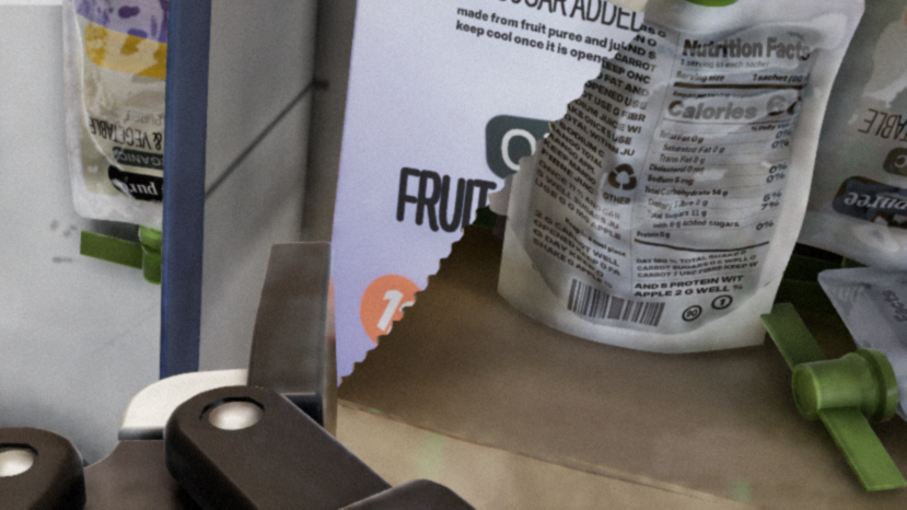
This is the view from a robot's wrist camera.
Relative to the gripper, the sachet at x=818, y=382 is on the right.
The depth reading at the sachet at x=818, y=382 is 33.6 centimeters.
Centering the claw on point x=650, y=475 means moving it 3.3 centimeters to the right and 10.8 centimeters down.
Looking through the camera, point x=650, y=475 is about 31.6 centimeters away.
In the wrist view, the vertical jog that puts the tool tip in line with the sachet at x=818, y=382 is 9.7 centimeters down.
